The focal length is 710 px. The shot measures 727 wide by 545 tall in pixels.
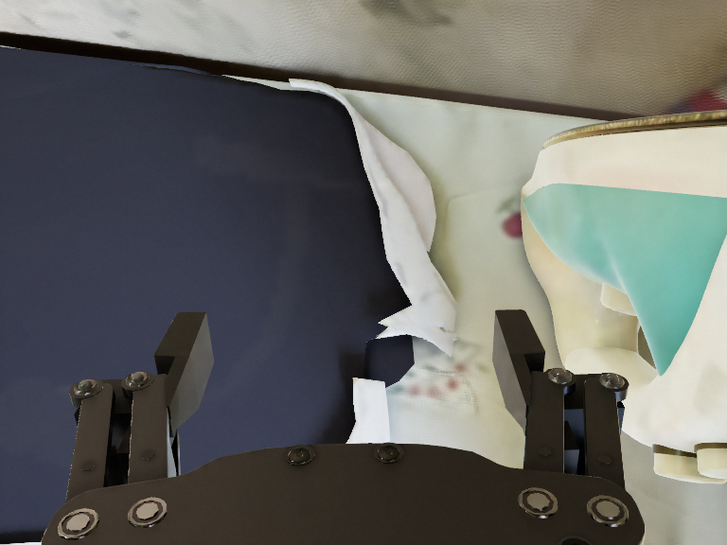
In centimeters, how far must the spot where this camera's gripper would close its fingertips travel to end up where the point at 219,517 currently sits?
7.3

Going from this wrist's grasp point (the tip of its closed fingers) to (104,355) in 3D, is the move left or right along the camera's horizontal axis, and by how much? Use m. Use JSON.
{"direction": "left", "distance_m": 0.133}

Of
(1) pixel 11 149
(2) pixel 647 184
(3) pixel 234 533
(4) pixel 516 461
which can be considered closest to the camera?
(3) pixel 234 533

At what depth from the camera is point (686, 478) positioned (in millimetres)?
240

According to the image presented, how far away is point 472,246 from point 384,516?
0.294 metres

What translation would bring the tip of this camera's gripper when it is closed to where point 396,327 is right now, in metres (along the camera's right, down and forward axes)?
(0.020, 0.012, 0.194)

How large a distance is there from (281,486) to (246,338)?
265 millimetres

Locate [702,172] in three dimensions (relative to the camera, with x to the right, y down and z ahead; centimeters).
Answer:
(9.4, -2.8, 19.6)

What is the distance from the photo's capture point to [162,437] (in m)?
0.131

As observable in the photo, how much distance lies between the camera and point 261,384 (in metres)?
0.368

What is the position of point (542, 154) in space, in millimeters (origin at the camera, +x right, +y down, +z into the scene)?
(82, -54, 323)

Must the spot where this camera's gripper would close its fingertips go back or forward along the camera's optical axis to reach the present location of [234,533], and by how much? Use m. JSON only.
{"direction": "back", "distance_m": 0.070}

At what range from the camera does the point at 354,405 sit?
1.181 feet

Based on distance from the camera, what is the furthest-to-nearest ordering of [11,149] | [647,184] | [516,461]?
[11,149]
[516,461]
[647,184]

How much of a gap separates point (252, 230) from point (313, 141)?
0.062 m

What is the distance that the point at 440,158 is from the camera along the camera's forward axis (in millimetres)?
402

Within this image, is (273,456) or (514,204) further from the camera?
(514,204)

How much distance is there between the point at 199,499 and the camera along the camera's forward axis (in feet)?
0.365

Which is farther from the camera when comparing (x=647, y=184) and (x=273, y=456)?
(x=647, y=184)

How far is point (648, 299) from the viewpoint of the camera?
0.233 meters

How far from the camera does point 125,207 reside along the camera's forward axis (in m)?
0.388

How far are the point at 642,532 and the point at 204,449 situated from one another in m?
0.290

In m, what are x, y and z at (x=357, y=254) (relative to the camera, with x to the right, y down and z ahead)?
(-0.003, -0.010, 0.384)

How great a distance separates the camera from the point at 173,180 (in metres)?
0.392

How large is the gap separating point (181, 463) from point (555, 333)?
0.207 meters

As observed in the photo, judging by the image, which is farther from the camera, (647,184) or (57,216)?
(57,216)

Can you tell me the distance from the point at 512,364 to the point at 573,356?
0.220 metres
